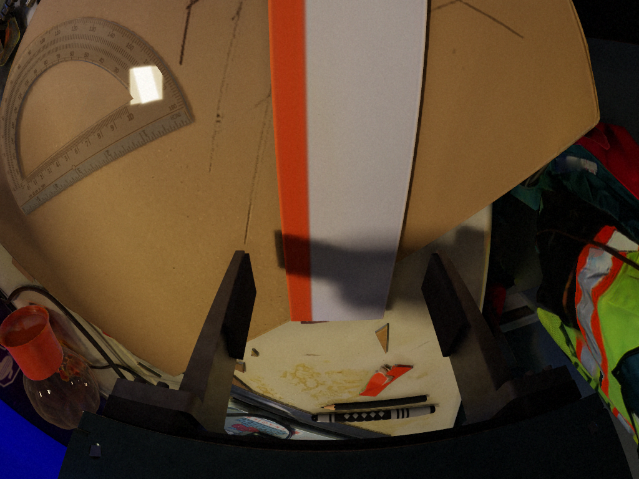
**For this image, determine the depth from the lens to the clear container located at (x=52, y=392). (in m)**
0.19 metres

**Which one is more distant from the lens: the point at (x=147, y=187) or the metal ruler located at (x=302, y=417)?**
the metal ruler located at (x=302, y=417)

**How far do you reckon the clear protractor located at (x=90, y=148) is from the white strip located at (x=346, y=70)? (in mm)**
126 millimetres

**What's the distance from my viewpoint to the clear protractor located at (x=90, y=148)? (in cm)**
11 centimetres

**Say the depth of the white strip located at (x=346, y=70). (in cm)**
10 centimetres

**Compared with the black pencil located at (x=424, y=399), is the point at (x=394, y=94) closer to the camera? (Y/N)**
Y

